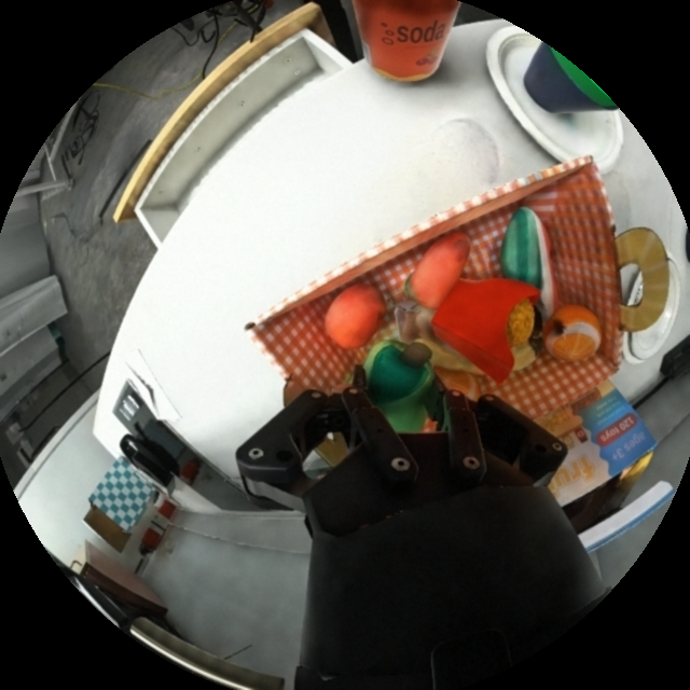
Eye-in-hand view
Query: If I'm looking through this camera, how far away is the red toy fruit at (347, 320), in millimeters? Digits only.
Result: 187
Query: Tell me how far into the scene the point at (441, 177) sits, measured from the camera. Answer in millimeters. Digits only.
Result: 171
Query: need distance the watermelon slice at (533, 238) to the toy orange at (577, 343)
Answer in millimeters. Digits only.
Result: 90
Query: Would you say the white paper at (149, 387) or the pinkish-red toy fruit at (443, 272) is farther from the camera?
Result: white paper
